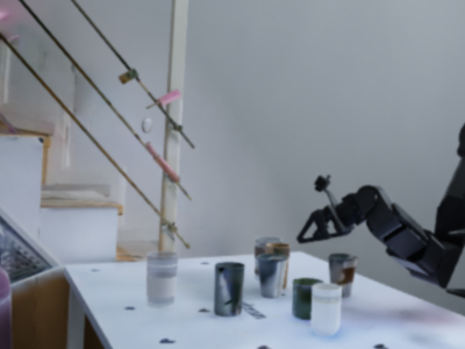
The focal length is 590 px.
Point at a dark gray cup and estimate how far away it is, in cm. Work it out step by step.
Position in the image: (229, 272)
Edges: (227, 316), (230, 261)
Apparent span = sqrt((230 - 227)^2 + (316 - 261)^2) = 55 px
Physical span: about 12.8 cm
Distance = focal length * physical span / apparent span = 590 * 12.8 / 55 = 137.3 cm
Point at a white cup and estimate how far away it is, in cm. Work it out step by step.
Position in the image: (323, 304)
Edges: (326, 282), (326, 336)
Apparent span = 336 - 282 = 54 px
Physical span: about 11.2 cm
Distance = focal length * physical span / apparent span = 590 * 11.2 / 54 = 122.4 cm
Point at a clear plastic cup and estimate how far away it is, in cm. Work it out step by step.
Position in the image: (164, 268)
Edges: (162, 251), (162, 308)
Apparent span = 308 - 251 = 57 px
Physical span: about 13.8 cm
Distance = focal length * physical span / apparent span = 590 * 13.8 / 57 = 142.8 cm
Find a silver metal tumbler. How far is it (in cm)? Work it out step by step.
Position in the image: (269, 282)
Edges: (272, 253), (272, 298)
Apparent span = 298 - 253 = 45 px
Physical span: about 12.3 cm
Distance = focal length * physical span / apparent span = 590 * 12.3 / 45 = 161.3 cm
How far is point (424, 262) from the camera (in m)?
1.36
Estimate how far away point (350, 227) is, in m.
1.34
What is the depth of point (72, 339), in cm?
171.7
